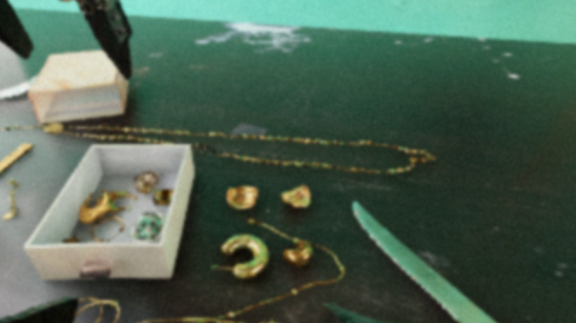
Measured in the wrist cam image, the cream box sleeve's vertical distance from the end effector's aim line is 5 in up.
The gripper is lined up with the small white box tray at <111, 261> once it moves 2 in to the left and 0 in up.
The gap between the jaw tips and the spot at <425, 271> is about 5 in.
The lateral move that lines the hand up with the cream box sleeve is 5 in to the left.
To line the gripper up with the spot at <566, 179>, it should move 9 in to the right and 2 in up.
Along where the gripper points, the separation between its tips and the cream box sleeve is 7 in.
